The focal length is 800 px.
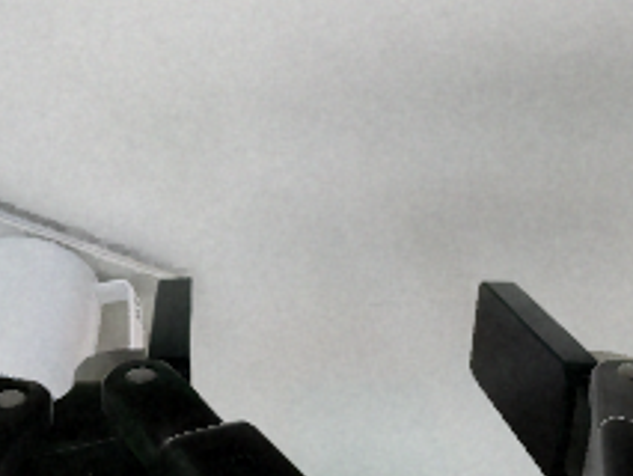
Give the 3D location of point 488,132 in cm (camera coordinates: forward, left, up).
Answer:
(42.2, -8.5, 5.6)

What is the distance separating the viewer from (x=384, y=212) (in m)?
0.449

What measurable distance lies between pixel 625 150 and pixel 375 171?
0.128 meters

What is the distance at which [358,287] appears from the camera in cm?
48.3

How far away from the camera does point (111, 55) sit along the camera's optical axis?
1.212ft

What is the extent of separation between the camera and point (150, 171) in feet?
1.361

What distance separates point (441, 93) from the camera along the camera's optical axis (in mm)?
404

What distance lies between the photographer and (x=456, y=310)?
50.3 centimetres

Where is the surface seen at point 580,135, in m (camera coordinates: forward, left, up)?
(0.429, -0.132, 0.055)

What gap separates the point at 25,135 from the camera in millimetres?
392

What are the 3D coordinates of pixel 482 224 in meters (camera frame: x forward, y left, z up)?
(0.461, -0.089, 0.009)

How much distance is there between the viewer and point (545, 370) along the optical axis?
14.3 centimetres

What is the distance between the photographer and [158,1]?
355mm
